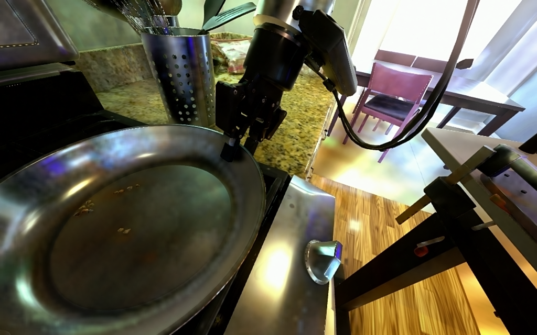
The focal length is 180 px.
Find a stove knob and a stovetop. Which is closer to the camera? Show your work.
Stove knob: at (318, 257), depth ≈ 21.1 cm
Stovetop: at (119, 119), depth ≈ 38.7 cm
Comparison: 21.1 < 38.7
Closer: stove knob
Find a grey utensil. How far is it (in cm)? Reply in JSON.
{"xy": [220, 20], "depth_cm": 32.4}
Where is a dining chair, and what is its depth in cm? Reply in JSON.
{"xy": [401, 116], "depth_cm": 161.0}
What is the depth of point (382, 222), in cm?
134.4
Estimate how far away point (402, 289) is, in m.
1.022
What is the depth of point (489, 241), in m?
0.346
